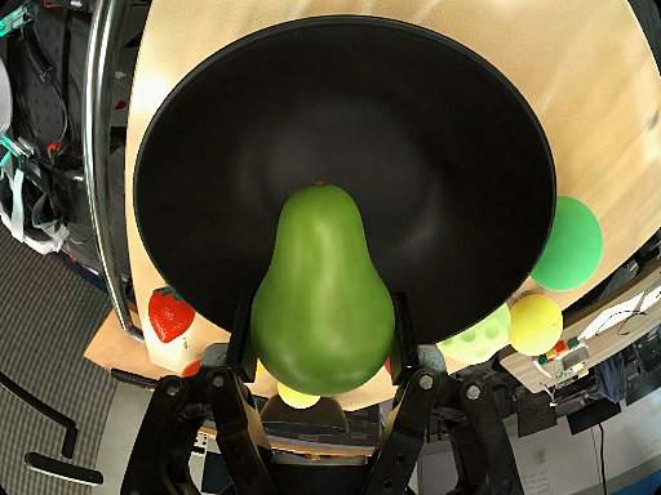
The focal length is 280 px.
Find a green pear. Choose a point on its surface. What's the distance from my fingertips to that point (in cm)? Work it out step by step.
Where the fingertips would meet: at (323, 295), depth ≈ 13.3 cm
Green pear: at (332, 300), depth ≈ 9.4 cm
Ahead = object depth - fingertip depth = 9.4 - 13.3 = -3.9 cm
Right of the fingertips ≈ 0.4 cm
Down from the fingertips ≈ -0.5 cm
Straight-line distance = √(ahead² + right² + down²) = √((-3.9)² + 0.4² + (-0.5)²) = 4.0 cm
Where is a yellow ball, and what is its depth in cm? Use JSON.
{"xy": [541, 316], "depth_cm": 19.2}
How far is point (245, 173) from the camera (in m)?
0.142
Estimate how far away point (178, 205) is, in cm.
11.4
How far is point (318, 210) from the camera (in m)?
0.091
